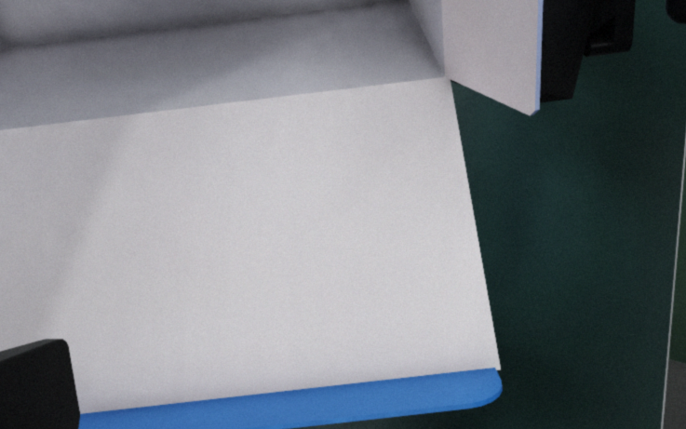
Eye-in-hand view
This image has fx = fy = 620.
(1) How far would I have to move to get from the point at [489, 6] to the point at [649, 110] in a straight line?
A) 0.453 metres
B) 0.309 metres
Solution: B
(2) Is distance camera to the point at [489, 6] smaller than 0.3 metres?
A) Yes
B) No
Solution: A
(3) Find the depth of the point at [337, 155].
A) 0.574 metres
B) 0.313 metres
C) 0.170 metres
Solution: C
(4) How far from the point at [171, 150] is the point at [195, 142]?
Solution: 0.007 metres
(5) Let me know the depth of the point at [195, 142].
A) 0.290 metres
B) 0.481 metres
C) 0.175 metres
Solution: C
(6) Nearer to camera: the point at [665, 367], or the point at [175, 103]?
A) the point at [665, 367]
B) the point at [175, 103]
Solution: B
